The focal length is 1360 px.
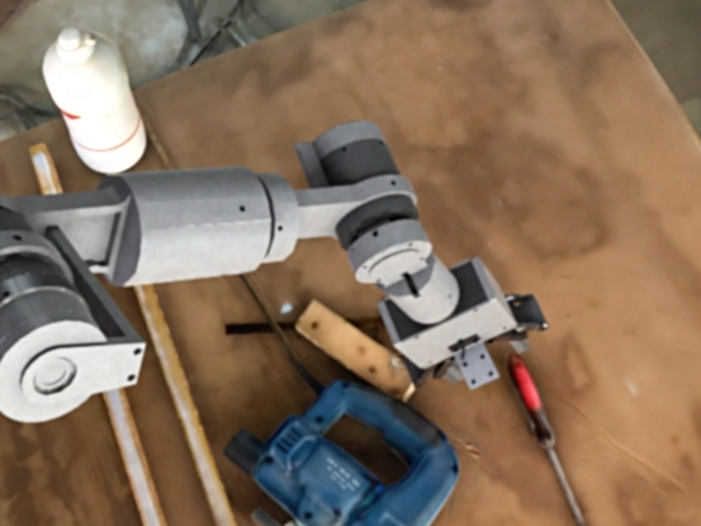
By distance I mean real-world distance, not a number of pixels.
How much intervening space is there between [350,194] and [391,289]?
0.295 feet

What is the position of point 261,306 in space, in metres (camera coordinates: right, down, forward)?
(-0.093, 0.045, 1.425)

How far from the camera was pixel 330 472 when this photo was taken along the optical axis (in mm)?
1300

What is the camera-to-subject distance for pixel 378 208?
3.058 feet

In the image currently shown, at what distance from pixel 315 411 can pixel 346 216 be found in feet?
1.46

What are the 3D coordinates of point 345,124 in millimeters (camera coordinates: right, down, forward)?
(-4, -98, 958)

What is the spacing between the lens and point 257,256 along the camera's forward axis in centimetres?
87.9

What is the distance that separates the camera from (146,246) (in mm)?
822

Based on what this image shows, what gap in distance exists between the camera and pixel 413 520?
4.234 feet

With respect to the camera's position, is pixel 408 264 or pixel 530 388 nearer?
pixel 408 264

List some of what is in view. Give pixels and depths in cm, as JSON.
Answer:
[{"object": "tan wooden block", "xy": [396, 375], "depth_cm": 137.1}, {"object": "long wooden strip", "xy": [185, 406], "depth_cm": 135.2}, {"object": "white bottle", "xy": [91, 128], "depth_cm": 140.9}]

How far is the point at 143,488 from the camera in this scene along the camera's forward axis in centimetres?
132.2

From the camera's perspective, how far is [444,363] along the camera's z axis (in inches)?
46.69

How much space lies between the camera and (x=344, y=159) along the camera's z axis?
3.111 feet

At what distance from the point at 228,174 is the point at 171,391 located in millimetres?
530

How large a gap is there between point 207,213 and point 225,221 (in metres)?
0.01

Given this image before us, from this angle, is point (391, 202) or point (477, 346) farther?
point (477, 346)

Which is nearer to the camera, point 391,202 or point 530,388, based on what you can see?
point 391,202
